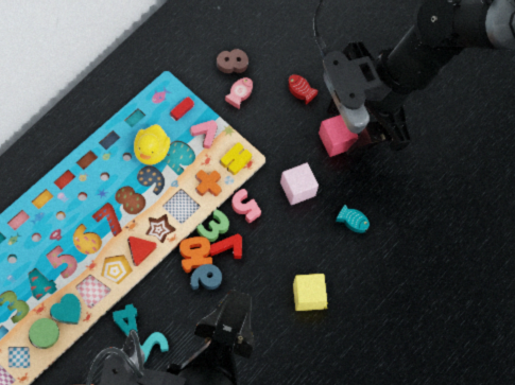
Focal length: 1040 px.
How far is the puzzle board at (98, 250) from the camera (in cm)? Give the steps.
Physical span ≈ 18.0 cm
Edge pixels: (35, 183), (133, 287)
Apparent span = √((133 - 35)² + (287 - 183)²) = 143 px
Distance = focal length · physical span / apparent span = 1040 · 18.0 / 143 = 130.9 cm
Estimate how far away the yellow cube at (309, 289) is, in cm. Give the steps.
Physical span ≈ 4.3 cm
Edge pixels: (308, 274), (311, 309)
Apparent span = √((311 - 308)² + (309 - 274)²) = 35 px
Distance = focal length · physical span / apparent span = 1040 · 4.3 / 35 = 127.8 cm
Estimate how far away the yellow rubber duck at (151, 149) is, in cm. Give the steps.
Physical span ≈ 4.9 cm
Edge pixels: (151, 125), (151, 164)
Apparent span = 164 - 125 = 39 px
Distance = focal length · physical span / apparent span = 1040 · 4.9 / 39 = 130.7 cm
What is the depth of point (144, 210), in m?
1.267
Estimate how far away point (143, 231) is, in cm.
125.8
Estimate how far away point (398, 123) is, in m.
1.225
